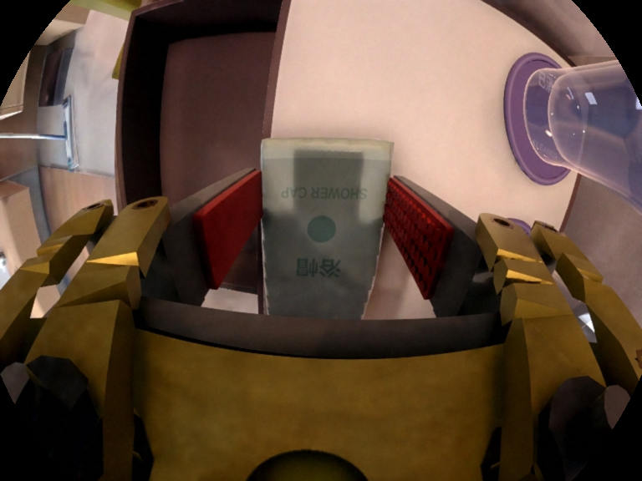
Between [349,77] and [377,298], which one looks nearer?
[349,77]

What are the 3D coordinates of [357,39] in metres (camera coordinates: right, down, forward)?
(0.017, -0.094, 0.084)

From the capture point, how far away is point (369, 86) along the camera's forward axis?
9.4 cm

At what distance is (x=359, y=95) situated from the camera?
0.10 m

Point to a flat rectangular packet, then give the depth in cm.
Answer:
(338, 254), 11.6 cm

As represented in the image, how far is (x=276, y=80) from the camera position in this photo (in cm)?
9.4

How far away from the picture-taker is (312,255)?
117 mm

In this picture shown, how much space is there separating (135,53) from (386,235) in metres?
0.23

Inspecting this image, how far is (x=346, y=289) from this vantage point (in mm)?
124

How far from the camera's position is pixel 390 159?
3.74 inches

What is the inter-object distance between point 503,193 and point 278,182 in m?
0.13

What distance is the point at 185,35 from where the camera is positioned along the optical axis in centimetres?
13.2

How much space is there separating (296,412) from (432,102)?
128 mm

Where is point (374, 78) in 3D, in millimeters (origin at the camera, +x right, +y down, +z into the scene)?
(25, -76, 93)

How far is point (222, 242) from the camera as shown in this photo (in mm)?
62

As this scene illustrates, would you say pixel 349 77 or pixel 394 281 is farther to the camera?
pixel 394 281

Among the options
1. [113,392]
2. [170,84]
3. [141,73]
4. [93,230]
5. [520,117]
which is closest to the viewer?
[113,392]

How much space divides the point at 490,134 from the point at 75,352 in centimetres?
15.8
